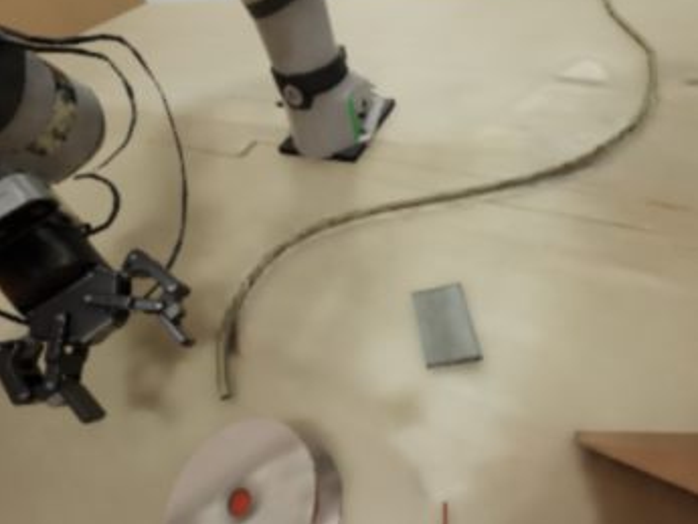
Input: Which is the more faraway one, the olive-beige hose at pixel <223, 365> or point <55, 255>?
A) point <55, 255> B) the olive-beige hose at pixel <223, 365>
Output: B
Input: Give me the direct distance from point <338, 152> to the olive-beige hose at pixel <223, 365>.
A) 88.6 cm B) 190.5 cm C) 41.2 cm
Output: C
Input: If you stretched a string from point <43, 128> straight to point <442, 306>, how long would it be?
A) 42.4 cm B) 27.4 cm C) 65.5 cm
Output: A
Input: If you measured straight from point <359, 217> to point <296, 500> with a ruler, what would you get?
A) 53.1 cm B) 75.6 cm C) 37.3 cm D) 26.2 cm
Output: C
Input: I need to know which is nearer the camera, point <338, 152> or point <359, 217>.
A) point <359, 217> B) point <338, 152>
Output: A
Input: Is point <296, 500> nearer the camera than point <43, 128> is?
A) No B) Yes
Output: B
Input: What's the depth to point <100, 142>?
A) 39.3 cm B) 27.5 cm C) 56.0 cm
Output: A
